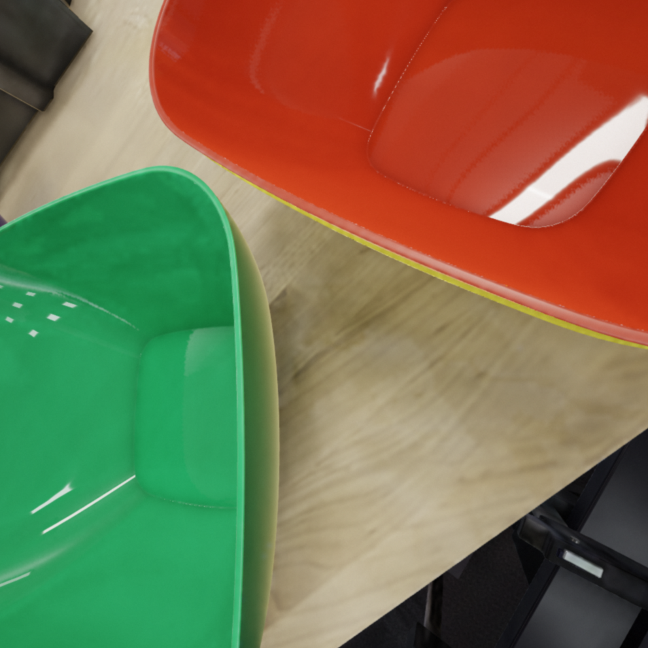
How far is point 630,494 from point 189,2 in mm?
336

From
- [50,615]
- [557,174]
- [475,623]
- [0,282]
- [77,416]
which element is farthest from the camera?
[475,623]

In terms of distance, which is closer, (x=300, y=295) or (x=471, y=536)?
(x=471, y=536)

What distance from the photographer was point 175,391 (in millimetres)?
196

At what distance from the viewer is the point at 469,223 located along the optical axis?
12.2cm

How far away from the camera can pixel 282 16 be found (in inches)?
4.92

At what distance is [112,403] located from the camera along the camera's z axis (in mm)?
203

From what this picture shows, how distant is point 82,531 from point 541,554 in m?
0.479

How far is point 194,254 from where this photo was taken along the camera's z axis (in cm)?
14.9

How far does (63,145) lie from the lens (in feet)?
0.987

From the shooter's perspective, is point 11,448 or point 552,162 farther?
point 11,448

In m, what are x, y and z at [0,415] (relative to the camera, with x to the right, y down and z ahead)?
(-0.183, 0.052, 0.174)

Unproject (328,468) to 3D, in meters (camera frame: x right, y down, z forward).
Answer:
(0.002, 0.073, 0.155)

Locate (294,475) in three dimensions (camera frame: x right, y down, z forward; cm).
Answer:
(-1.5, 8.0, 16.2)

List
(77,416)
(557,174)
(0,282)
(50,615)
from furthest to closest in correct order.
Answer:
1. (77,416)
2. (0,282)
3. (50,615)
4. (557,174)

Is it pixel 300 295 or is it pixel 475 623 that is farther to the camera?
pixel 475 623

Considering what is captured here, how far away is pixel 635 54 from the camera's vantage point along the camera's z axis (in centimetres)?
11.5

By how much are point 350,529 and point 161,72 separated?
0.655ft

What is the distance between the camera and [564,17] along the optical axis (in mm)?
126

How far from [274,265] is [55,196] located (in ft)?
0.885

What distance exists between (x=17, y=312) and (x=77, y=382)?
0.052 metres

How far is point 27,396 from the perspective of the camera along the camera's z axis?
0.597 ft

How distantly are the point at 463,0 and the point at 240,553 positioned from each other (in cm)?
23.6
